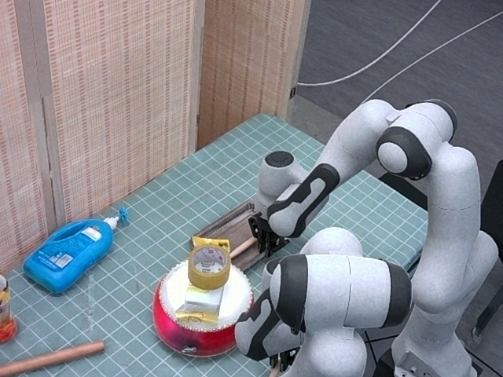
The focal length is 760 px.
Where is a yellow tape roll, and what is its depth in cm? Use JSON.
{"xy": [218, 252], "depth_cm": 177.2}
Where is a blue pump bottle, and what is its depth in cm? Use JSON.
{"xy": [55, 261], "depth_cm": 185.4}
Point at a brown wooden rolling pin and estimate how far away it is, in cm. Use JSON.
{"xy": [100, 344], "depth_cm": 175.8}
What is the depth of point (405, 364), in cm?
185.4
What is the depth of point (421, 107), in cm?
157.3
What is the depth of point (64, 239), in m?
1.918
